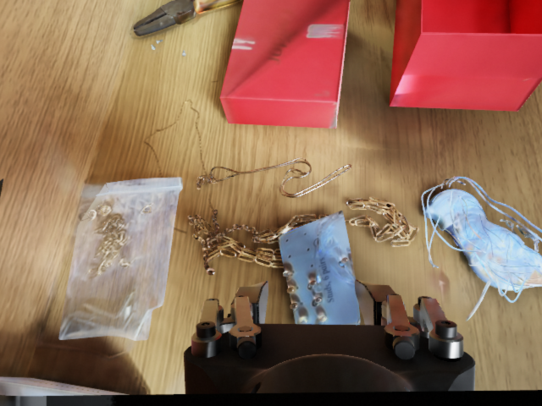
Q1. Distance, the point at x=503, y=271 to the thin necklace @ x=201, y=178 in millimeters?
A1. 228 mm

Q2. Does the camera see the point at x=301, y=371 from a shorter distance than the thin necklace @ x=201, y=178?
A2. yes

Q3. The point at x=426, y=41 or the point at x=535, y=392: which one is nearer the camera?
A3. the point at x=535, y=392

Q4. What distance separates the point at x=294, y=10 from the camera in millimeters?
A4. 341 mm

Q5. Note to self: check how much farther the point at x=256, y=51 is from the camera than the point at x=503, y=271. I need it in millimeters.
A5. 82 mm

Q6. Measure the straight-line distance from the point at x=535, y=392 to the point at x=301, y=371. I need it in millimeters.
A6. 81 mm

